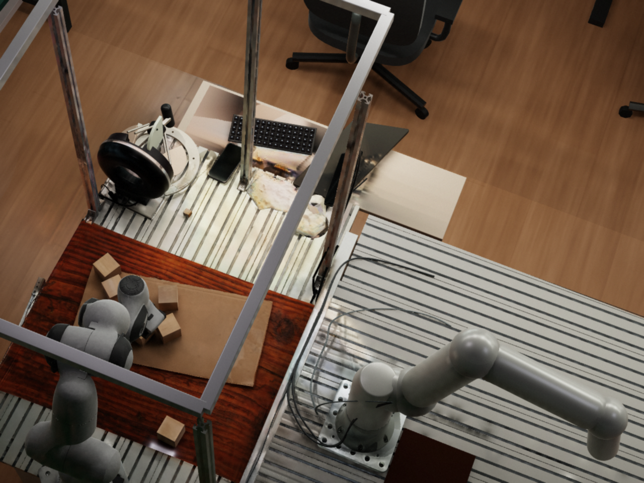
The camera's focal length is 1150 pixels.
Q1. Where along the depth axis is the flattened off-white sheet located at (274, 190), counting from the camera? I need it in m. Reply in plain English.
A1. About 3.78 meters from the camera.

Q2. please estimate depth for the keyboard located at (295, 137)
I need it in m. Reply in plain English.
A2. It's about 3.88 meters away.

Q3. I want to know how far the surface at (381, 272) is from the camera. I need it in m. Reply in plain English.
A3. That's 3.60 meters.

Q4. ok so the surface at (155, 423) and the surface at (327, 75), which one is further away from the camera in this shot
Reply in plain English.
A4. My answer is the surface at (327, 75).

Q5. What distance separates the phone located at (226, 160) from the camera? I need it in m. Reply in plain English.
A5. Roughly 3.82 meters.

